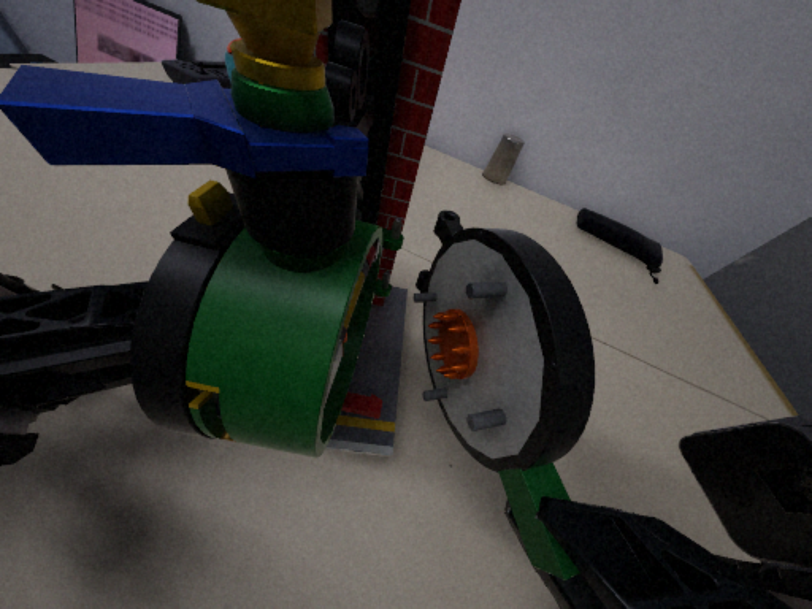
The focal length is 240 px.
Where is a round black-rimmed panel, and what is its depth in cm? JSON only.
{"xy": [495, 379], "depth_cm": 8.1}
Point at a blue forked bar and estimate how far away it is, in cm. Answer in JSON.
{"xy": [49, 122], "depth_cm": 2.9}
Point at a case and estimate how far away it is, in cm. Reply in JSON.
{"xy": [273, 395], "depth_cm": 6.0}
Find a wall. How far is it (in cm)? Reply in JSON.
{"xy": [403, 154], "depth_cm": 12.8}
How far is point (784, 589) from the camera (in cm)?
6.9
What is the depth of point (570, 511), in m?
0.065
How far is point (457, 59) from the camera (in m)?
0.469
